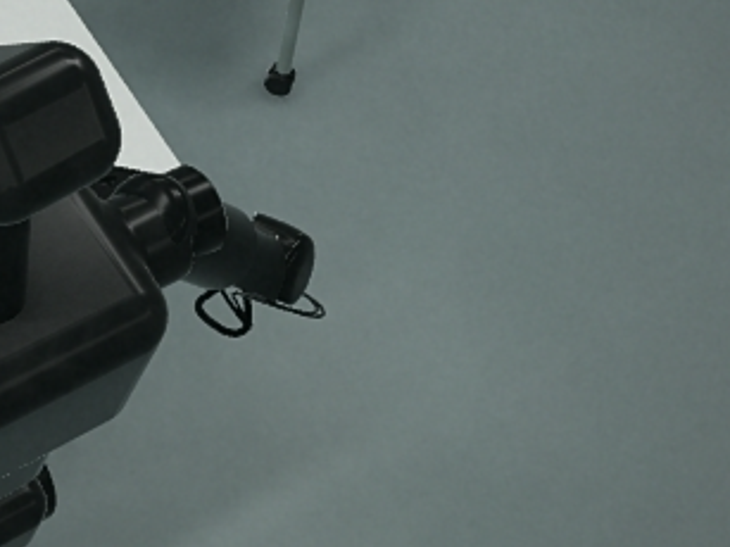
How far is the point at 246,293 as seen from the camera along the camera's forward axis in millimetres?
1925

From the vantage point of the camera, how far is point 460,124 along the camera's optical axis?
357.3 cm

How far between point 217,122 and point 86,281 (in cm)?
174.1

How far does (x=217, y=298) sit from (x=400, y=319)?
0.332 metres

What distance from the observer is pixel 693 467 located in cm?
337.3

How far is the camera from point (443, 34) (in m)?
3.666

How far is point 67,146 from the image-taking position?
4.777ft

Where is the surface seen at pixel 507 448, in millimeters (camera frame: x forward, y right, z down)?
(3266, 243, 300)

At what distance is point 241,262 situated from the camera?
1888 millimetres

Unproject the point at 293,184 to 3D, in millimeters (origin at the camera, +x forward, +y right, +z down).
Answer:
(3383, -128, -160)

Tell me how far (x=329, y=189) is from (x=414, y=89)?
30.5cm

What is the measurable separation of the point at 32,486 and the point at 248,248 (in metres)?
0.407

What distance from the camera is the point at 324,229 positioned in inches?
132.22

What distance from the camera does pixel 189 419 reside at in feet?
10.134

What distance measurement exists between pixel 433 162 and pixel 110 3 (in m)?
0.663

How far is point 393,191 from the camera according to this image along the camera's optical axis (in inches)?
135.75

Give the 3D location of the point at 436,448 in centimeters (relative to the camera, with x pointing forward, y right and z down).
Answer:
(321.9, 12.0, 29.6)
